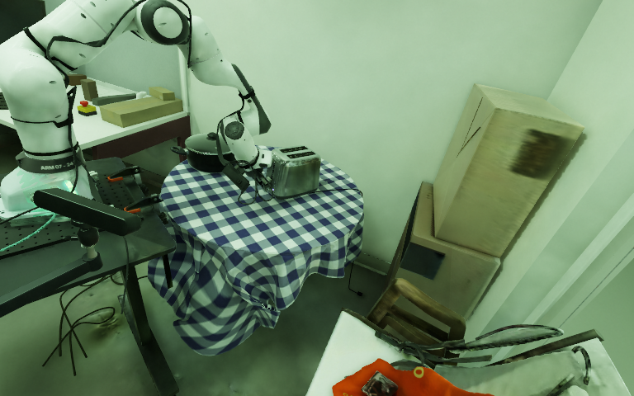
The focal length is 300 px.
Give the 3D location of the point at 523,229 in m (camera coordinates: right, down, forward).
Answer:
(0.763, 0.117, 1.099)

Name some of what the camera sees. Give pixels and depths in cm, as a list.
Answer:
- black cooking pot (206, 163): 135.2 cm
- long brown box (129, 108): 172.2 cm

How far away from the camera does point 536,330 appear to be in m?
0.744

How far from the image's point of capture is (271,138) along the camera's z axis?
1910mm

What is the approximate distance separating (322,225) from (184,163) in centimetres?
75.7

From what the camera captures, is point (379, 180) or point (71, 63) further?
point (379, 180)

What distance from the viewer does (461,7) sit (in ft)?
4.154

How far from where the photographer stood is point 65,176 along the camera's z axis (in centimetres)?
79.2

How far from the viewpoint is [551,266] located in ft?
3.085

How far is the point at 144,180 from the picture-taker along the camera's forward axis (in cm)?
253.4

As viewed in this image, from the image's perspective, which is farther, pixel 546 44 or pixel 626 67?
pixel 546 44

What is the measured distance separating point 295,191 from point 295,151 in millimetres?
178

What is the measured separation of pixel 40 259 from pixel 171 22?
661 mm

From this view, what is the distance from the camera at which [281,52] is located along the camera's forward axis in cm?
163.5

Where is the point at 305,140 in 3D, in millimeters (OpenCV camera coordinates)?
(-68, -352, 1826)

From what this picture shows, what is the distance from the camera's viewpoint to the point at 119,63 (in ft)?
6.751

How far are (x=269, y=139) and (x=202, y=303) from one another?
111.3 centimetres
